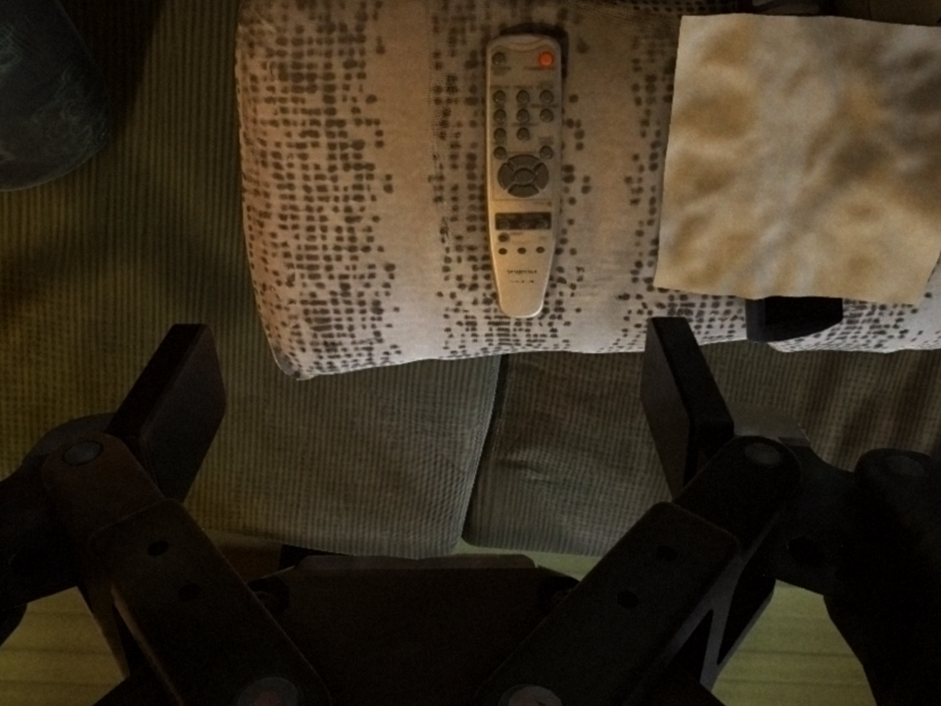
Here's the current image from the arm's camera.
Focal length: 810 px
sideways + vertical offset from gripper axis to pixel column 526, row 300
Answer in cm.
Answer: 4.8 cm right, 14.7 cm down.
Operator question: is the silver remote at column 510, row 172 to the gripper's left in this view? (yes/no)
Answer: No.
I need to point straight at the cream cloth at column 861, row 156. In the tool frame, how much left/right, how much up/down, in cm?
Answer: 24.1 cm right, 5.8 cm down.
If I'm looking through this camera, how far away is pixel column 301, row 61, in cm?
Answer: 47.2 cm.
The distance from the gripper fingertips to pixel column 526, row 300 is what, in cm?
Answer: 33.0 cm.
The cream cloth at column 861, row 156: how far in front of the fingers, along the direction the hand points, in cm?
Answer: 30.1 cm.
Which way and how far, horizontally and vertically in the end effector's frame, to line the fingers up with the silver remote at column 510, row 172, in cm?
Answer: 3.7 cm right, 6.8 cm down.
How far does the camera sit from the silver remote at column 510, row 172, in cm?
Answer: 47.6 cm.
